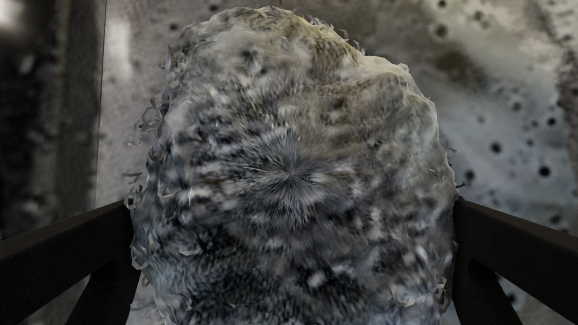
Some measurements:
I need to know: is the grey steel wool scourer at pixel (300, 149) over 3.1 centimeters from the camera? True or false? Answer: True.
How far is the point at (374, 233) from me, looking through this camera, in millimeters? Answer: About 66 millimeters.
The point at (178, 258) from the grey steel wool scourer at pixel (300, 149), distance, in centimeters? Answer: About 3.1 centimeters.
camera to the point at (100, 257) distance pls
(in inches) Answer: About 2.5 inches.
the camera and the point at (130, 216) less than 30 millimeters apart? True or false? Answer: False.
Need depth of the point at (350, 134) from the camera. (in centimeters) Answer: About 6.8 centimeters.
